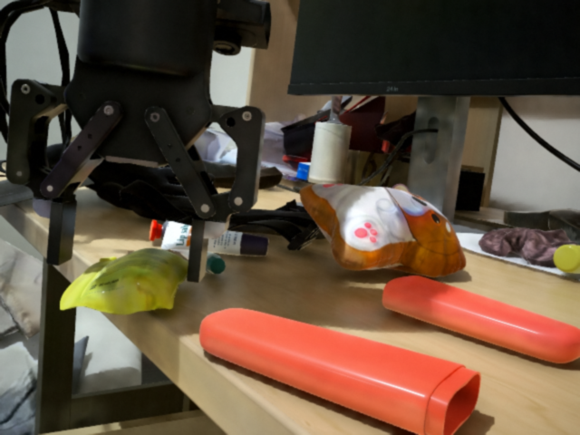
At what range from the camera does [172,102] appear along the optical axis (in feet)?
1.116

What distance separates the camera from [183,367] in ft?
0.938

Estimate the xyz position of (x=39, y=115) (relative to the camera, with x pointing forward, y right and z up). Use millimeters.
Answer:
(347, -142, 58)

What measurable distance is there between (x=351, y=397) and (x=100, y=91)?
8.73 inches

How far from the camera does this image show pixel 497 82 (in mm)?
629

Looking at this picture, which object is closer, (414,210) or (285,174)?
(414,210)

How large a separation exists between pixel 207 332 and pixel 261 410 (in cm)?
4.8

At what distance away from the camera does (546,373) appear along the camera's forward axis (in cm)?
29.0

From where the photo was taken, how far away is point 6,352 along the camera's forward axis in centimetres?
146.8

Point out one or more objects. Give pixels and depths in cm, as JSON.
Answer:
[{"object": "coral-red case", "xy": [300, 350], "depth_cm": 23.7}, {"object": "yellow pouch", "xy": [162, 275], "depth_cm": 33.1}, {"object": "mauve scrunchie", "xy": [538, 242], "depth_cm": 59.6}, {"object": "white cylinder", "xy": [337, 133], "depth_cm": 110.0}]

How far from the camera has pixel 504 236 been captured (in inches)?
24.21

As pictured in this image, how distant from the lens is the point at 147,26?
0.311m

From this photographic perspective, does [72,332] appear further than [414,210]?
Yes

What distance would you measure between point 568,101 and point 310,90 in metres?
0.425

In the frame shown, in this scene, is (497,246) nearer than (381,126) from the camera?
Yes

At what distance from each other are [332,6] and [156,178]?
1.226 feet

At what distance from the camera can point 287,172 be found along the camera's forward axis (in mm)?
1223

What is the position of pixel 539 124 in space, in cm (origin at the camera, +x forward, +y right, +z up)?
(103.7, 42.3, 15.7)
